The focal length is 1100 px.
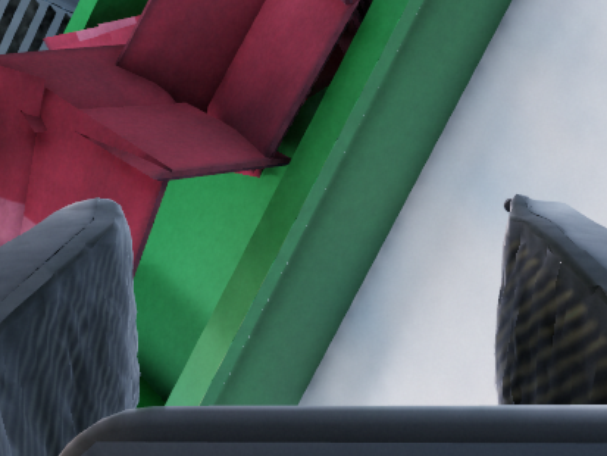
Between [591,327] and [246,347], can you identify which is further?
[246,347]

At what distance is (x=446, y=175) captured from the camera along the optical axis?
1.771 ft

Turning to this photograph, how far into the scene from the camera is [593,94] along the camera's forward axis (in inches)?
19.33

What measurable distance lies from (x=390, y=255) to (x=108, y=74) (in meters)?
0.17

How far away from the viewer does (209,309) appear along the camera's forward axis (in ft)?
2.08

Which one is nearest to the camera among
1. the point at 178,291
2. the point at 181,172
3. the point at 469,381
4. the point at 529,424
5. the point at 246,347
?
the point at 529,424

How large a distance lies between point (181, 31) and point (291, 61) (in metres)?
0.07

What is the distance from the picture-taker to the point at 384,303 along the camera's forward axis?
546 millimetres

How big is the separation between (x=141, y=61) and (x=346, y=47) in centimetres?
10.6

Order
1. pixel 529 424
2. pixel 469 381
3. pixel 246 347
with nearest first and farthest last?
pixel 529 424 → pixel 469 381 → pixel 246 347

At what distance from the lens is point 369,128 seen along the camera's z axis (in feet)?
1.71

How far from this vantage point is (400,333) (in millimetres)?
534

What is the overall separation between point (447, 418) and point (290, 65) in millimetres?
497

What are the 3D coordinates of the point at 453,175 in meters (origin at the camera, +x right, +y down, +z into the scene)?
(0.073, -0.026, 0.537)

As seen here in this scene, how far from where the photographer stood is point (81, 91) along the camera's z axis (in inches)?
20.60

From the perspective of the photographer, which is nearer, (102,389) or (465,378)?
(102,389)

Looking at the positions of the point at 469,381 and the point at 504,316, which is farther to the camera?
the point at 469,381

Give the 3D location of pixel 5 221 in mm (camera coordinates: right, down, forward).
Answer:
(-138, -3, 509)

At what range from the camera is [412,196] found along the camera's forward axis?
0.55m

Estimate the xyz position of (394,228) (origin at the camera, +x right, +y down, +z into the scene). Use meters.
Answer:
(0.046, 0.000, 0.555)

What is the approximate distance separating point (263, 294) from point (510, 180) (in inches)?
4.98

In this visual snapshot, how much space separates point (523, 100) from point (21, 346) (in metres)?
0.46

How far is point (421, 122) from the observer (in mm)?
538
